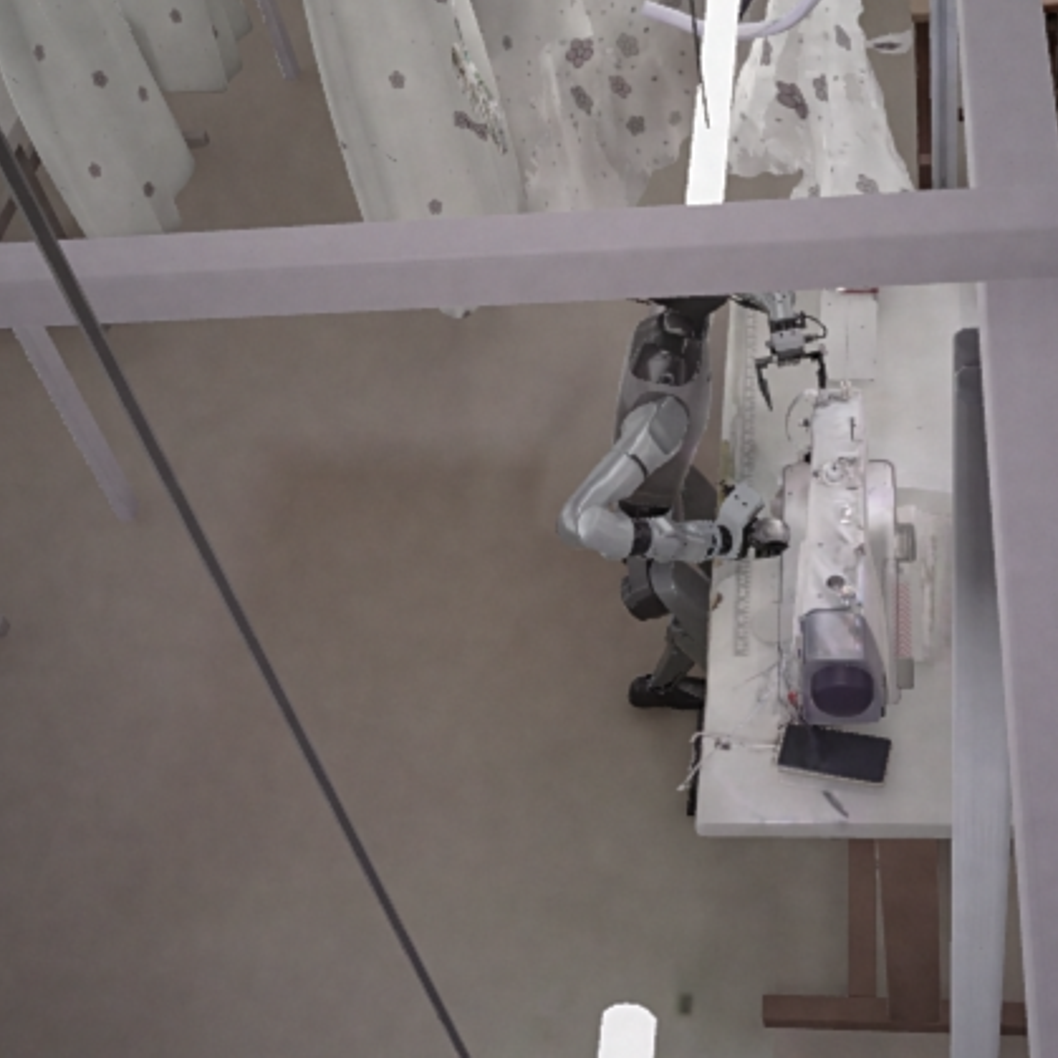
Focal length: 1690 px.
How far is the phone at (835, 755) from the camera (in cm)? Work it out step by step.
Actual span ≈ 15.6 cm
Edge pixels: (780, 746), (888, 764)
Apparent span = √((888 − 780)² + (764 − 746)²) = 109 px
Distance from the camera = focal length × actual span / apparent span = 1690 × 15.6 / 109 = 241.9 cm
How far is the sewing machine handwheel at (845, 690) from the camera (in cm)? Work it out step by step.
Actual span ≈ 8.4 cm
Edge pixels: (810, 690), (873, 690)
Apparent span = 873 − 810 = 63 px
Distance from the camera = focal length × actual span / apparent span = 1690 × 8.4 / 63 = 225.3 cm
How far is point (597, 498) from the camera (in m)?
2.458
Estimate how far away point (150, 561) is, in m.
3.986
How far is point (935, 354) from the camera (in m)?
2.936
